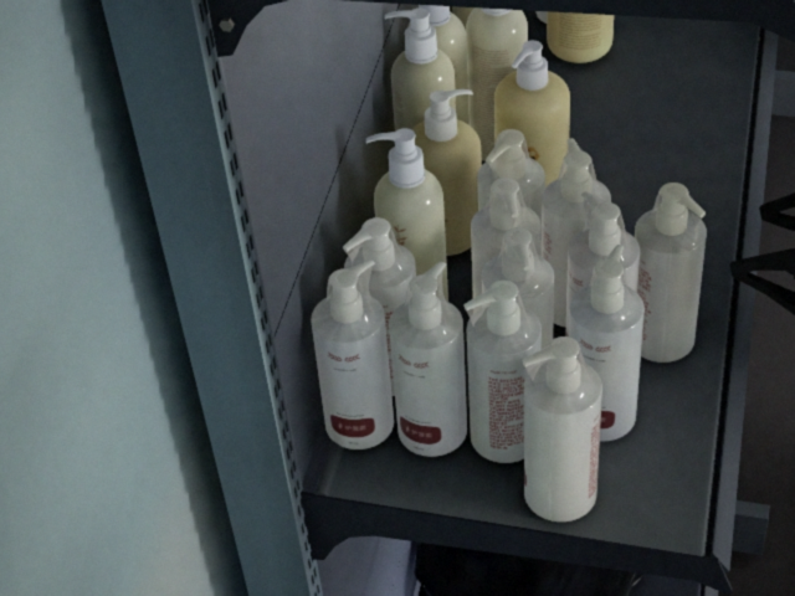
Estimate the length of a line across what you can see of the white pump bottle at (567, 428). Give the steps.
Actual size ~ 5.8 cm
Opposite edges: (524, 429), (599, 428)
Apparent size = sqrt((599 - 524)**2 + (429 - 428)**2) = 75 px
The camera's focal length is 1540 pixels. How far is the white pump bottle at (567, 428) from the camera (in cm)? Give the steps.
Depth = focal length * actual size / apparent size = 1540 * 5.8 / 75 = 119.1 cm
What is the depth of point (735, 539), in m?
2.574
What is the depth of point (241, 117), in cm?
103.4
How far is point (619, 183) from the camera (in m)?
1.533
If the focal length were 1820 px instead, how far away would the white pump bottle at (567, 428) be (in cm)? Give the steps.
Depth = focal length * actual size / apparent size = 1820 * 5.8 / 75 = 140.7 cm
